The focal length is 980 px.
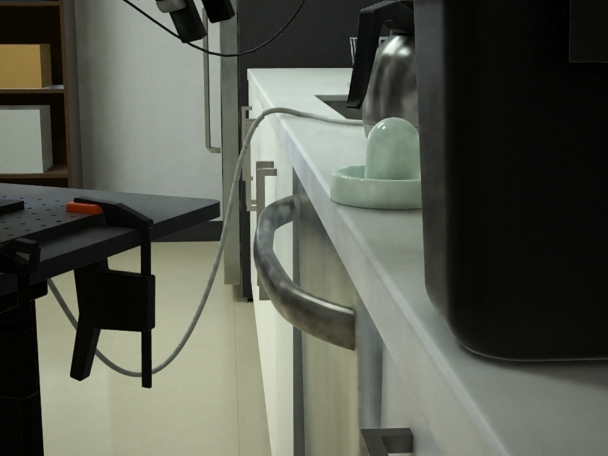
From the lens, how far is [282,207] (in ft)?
4.04

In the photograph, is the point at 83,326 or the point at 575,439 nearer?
the point at 575,439

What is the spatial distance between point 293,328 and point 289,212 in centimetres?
19.7

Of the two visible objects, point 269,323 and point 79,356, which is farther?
point 269,323

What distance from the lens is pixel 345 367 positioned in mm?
824

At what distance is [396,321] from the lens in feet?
1.68

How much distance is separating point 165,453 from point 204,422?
7.93 inches

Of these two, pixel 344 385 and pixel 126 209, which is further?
pixel 126 209

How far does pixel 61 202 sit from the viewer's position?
1135 millimetres

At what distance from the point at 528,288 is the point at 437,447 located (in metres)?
0.18

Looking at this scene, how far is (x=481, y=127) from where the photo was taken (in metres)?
0.38

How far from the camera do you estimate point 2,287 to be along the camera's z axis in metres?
0.86

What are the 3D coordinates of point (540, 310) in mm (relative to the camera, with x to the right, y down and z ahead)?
(95, 33, 394)

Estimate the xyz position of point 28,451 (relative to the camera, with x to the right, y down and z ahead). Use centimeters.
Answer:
(-24.8, 20.2, 88.7)

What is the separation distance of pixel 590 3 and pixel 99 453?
2.19 m

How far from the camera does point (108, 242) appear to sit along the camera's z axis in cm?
100.2

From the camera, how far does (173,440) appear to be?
244.5cm
